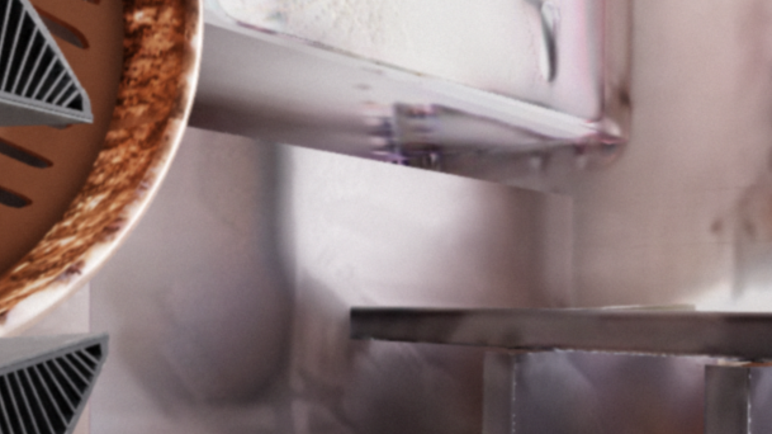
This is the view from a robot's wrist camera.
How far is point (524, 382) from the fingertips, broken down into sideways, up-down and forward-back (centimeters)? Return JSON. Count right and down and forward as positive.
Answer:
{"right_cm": 10.9, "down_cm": 9.8, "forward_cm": 39.2}
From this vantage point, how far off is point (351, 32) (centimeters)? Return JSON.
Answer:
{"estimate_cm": 57.5}
